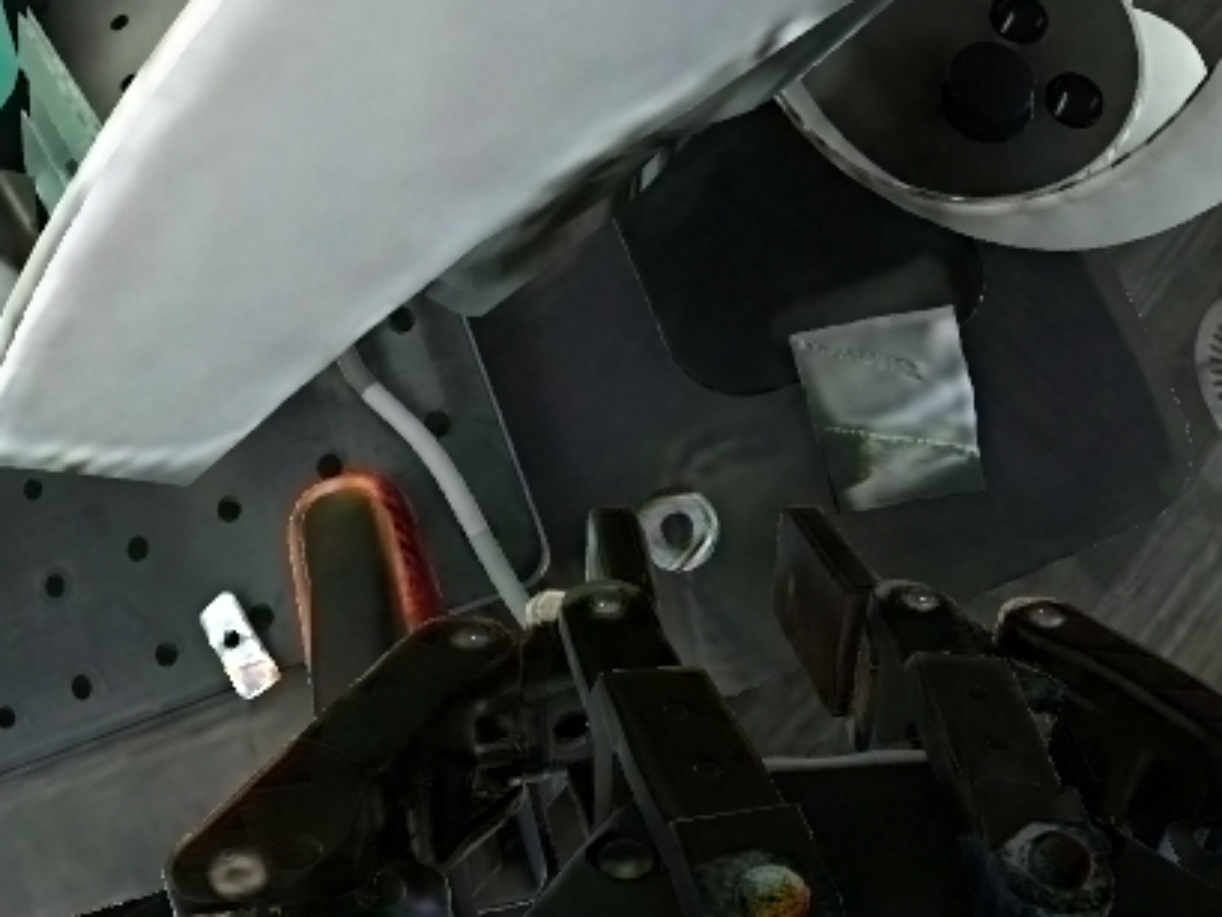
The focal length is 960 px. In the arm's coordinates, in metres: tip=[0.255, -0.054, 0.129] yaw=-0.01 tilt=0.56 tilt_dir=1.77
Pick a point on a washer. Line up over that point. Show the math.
Washer: pixel (673, 560)
Spot straight below the gripper: (698, 574)
Gap right in the image ≈ -0.005 m
Gap up in the image ≈ 0.003 m
Image right, in the arm's axes = (cos(yaw), sin(yaw)) = (cos(-0.01), sin(-0.01)) = (1.000, -0.010)
Image up, in the arm's axes = (-sin(yaw), cos(yaw)) = (0.010, 1.000)
Move = gap right × image right + gap up × image up = -0.005 × (1.000, -0.010) + 0.003 × (0.010, 1.000) = (-0.005, 0.003) m
Target = tip + move = (0.255, -0.054) + (-0.005, 0.003) = (0.250, -0.051) m
Length of the move = √((-0.005)² + 0.003²) = 0.006 m
Lined up to begin with (within 0.02 m)? 0.006 < 0.02, so yes
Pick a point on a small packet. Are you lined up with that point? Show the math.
Small packet: pixel (870, 416)
Spot straight below the gripper: (698, 574)
Gap right in the image ≈ 0.040 m
Gap up in the image ≈ 0.034 m
Image right, in the arm's axes = (cos(yaw), sin(yaw)) = (cos(-0.01), sin(-0.01)) = (1.000, -0.010)
Image up, in the arm's axes = (-sin(yaw), cos(yaw)) = (0.010, 1.000)
Move = gap right × image right + gap up × image up = 0.040 × (1.000, -0.010) + 0.034 × (0.010, 1.000) = (0.040, 0.034) m
Target = tip + move = (0.255, -0.054) + (0.040, 0.034) = (0.295, -0.020) m
Length of the move = √(0.040² + 0.034²) = 0.052 m
Lined up (within 0.02 m)? 0.052 ≥ 0.02, so no
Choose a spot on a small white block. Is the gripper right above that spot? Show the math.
Small white block: pixel (249, 679)
Spot straight below the gripper: (698, 574)
Gap right in the image ≈ -0.096 m
Gap up in the image ≈ -0.023 m
Image right, in the arm's axes = (cos(yaw), sin(yaw)) = (cos(-0.01), sin(-0.01)) = (1.000, -0.010)
Image up, in the arm's axes = (-sin(yaw), cos(yaw)) = (0.010, 1.000)
Move = gap right × image right + gap up × image up = -0.096 × (1.000, -0.010) + (-0.023) × (0.010, 1.000) = (-0.096, -0.022) m
Target = tip + move = (0.255, -0.054) + (-0.096, -0.022) = (0.159, -0.076) m
Length of the move = √((-0.096)² + (-0.022)²) = 0.098 m
Lined up (within 0.02 m)? 0.098 ≥ 0.02, so no
